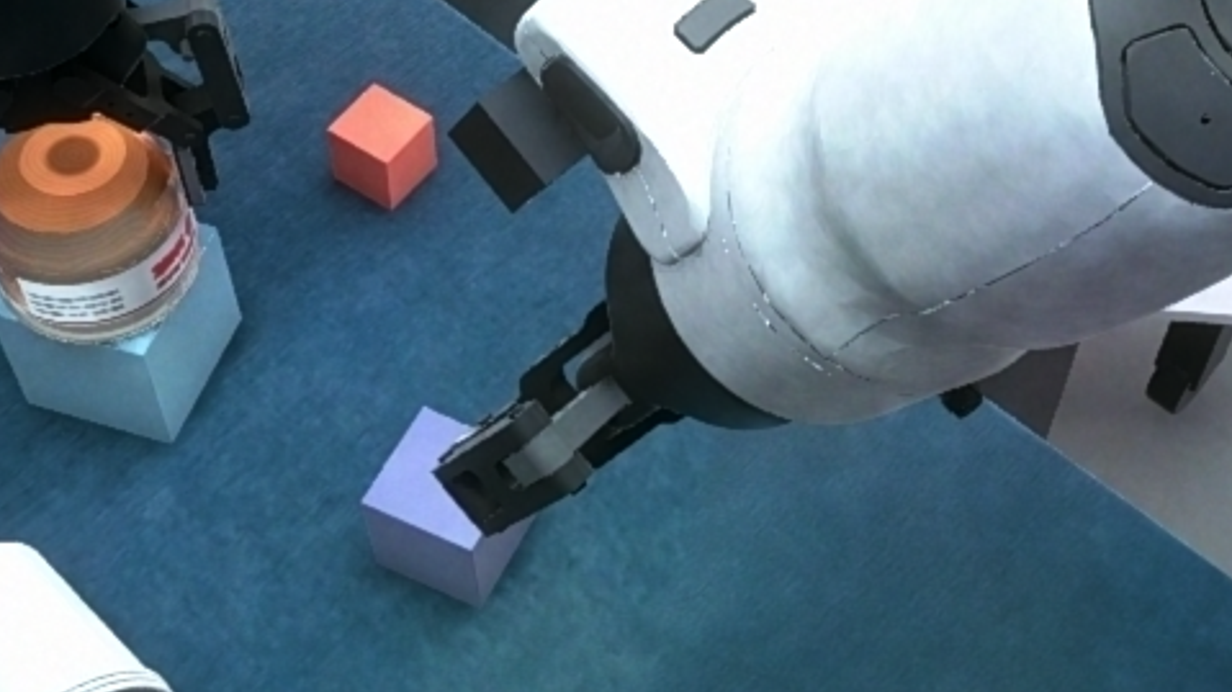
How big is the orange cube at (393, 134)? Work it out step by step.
Actual size ~ 5.0 cm
Endpoints: (346, 182), (419, 109)
Size in the image = sqrt((419 - 346)**2 + (182 - 109)**2) = 103 px
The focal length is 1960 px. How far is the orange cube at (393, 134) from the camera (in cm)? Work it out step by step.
Distance from the camera = focal length * actual size / size in the image = 1960 * 5.0 / 103 = 95.1 cm
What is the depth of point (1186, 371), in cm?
169.9
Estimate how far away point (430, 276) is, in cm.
91.0
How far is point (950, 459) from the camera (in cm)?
87.1
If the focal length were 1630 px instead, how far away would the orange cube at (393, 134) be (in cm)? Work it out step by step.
Distance from the camera = focal length * actual size / size in the image = 1630 * 5.0 / 103 = 79.1 cm
